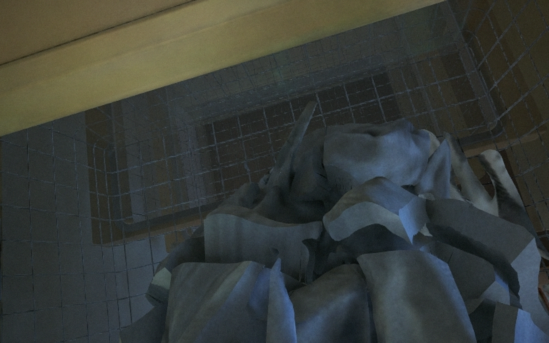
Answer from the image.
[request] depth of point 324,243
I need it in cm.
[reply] I'd say 21.3 centimetres.
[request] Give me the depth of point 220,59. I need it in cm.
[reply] It's roughly 19.5 centimetres from the lens.
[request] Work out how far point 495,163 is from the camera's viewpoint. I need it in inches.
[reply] The camera is 16.2 inches from point 495,163.
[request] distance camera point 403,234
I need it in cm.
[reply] I'd say 18.3 centimetres.
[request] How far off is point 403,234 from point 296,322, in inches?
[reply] Straight line: 2.5 inches.
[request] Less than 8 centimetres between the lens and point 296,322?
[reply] No.
